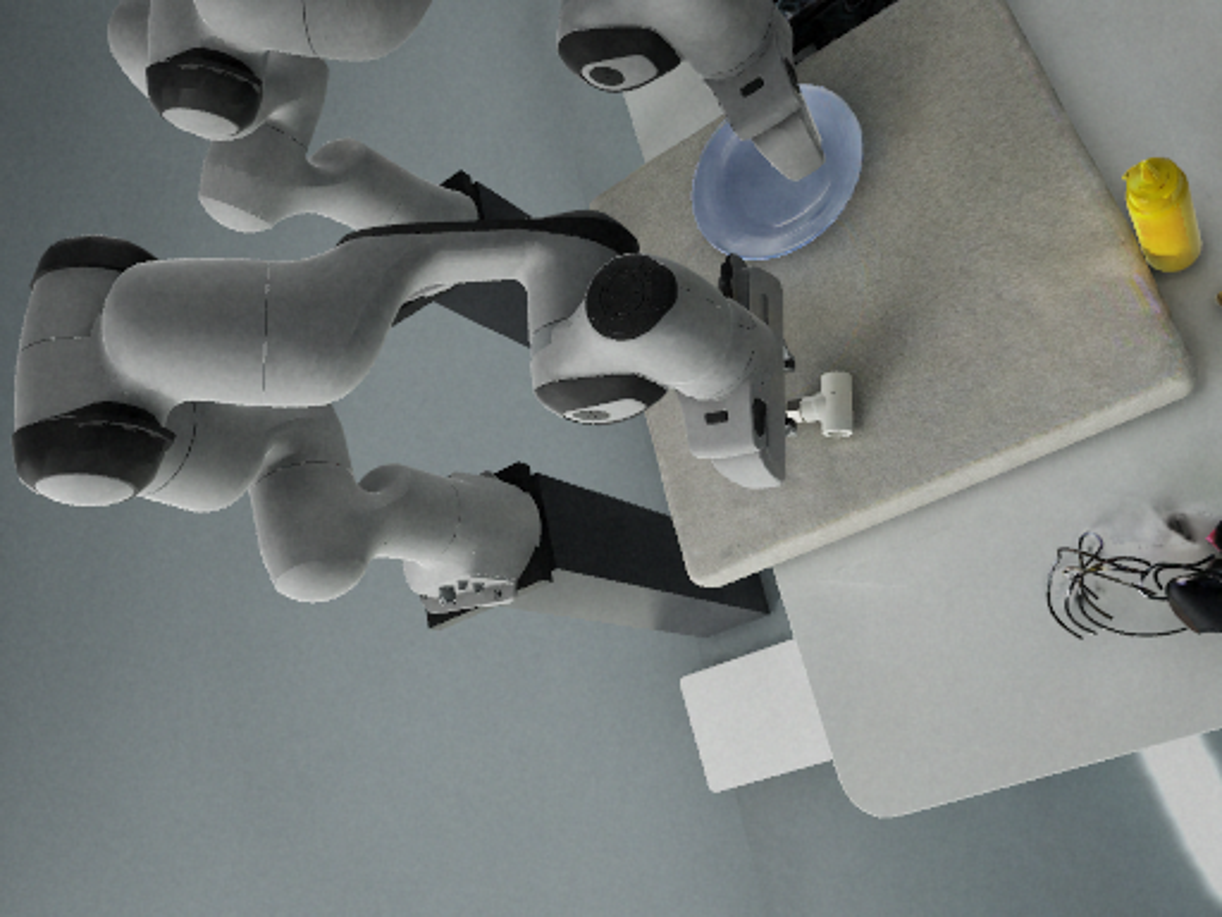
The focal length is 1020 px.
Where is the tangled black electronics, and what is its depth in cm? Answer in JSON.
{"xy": [1206, 595], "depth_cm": 83.8}
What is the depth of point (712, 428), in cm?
86.7
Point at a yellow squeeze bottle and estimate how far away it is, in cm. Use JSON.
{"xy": [1175, 223], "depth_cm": 84.4}
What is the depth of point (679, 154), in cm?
121.7
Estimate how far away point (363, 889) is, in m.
2.262
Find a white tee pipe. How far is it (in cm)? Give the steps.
Pixel: (841, 426)
Edge pixels: (787, 404), (852, 404)
Size in pixels = 852 − 787 = 65 px
Physical size ≈ 6.5 cm
Depth = focal length × physical size ÷ size in pixels = 1020 × 6.5 ÷ 65 = 102.0 cm
